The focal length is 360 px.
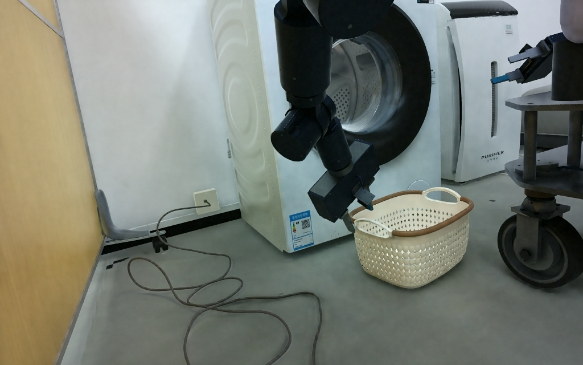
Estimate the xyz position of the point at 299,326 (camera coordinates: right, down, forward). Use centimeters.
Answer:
(1.6, 30.0, 75.3)

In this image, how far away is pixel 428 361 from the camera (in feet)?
2.02

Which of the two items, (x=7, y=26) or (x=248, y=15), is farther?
(x=248, y=15)

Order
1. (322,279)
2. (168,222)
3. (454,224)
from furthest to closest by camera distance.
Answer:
1. (168,222)
2. (322,279)
3. (454,224)

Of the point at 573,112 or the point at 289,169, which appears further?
the point at 289,169

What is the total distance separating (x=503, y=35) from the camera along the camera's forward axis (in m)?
1.48

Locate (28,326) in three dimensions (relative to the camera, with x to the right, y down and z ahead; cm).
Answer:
(-39.1, 21.3, 53.5)

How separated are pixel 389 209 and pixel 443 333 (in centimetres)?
40.6

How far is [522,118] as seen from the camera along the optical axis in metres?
1.96

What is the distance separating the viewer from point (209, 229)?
1413 mm

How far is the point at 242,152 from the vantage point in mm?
1246

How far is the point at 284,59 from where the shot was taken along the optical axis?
1.498ft

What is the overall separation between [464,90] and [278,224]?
94.8 centimetres

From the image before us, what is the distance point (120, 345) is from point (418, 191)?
839 mm

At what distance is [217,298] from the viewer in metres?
0.90

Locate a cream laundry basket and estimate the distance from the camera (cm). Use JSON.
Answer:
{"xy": [399, 254], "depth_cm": 79.8}

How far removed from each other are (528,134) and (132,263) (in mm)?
1151

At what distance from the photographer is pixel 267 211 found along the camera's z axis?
113.4cm
